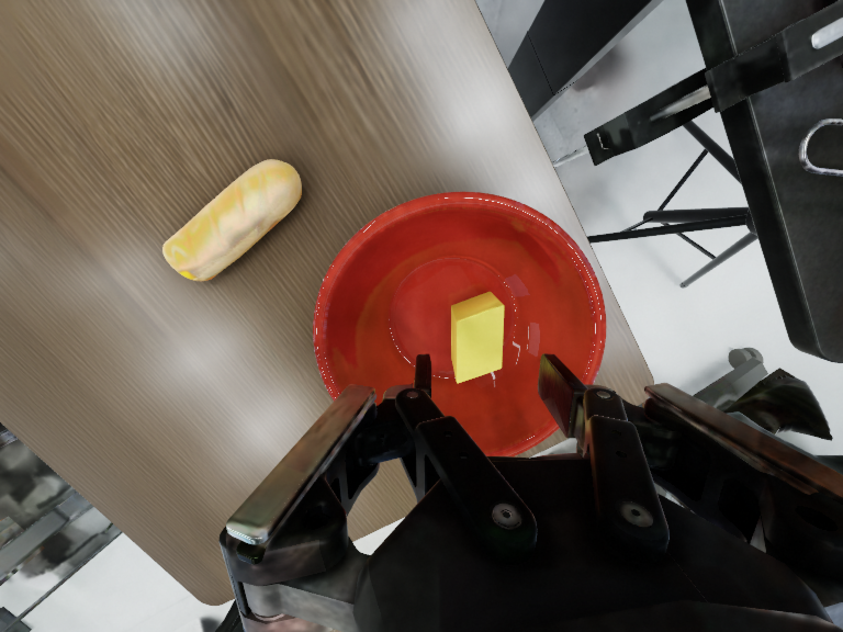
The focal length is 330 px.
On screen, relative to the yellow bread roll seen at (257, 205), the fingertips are lower.
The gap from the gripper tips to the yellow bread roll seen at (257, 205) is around 15.7 cm.
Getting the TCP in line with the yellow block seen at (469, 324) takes 0.5 cm to the left and 1.6 cm up.
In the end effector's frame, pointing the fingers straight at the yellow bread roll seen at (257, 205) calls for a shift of 12.7 cm to the left and 8.0 cm up.
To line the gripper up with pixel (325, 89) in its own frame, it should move 8.9 cm to the left and 14.5 cm up.
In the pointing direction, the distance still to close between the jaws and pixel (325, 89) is 6.8 cm.
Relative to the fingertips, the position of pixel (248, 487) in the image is lower.
